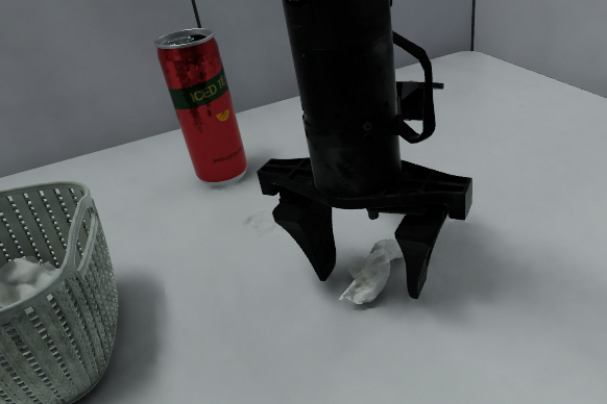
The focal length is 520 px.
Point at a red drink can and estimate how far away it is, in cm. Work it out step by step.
Location: (197, 98)
Endpoints: (181, 30), (229, 183)
Size in pixels = sqrt((229 - 181)^2 + (183 - 30)^2) = 160 px
Real size ≈ 15.5 cm
Depth = focal length * real size / size in pixels = 520 * 15.5 / 160 = 50.4 cm
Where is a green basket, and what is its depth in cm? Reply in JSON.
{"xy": [89, 320], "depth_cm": 31.6}
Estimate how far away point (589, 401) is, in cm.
29.7
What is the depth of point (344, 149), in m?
0.294
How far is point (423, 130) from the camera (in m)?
0.278
